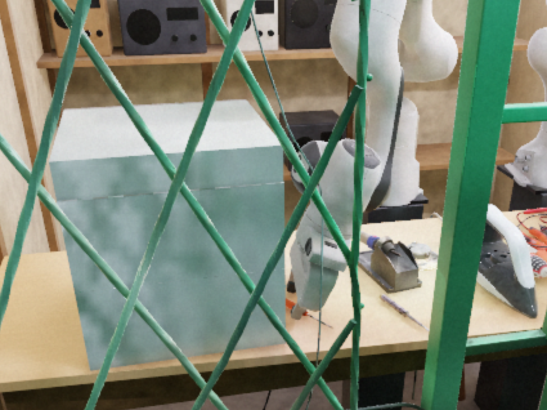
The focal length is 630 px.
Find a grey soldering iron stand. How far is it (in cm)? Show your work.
Position in the image: (399, 270)
Edge pixels: (376, 283), (409, 248)
Span in pixels = √((409 − 376)² + (283 − 248)²) = 48 px
Actual span ≈ 8.8 cm
Depth = focal length × actual span / span in pixels = 630 × 8.8 / 48 = 115.5 cm
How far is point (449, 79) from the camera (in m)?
2.69
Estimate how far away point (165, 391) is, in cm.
100.3
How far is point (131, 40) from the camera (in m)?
2.15
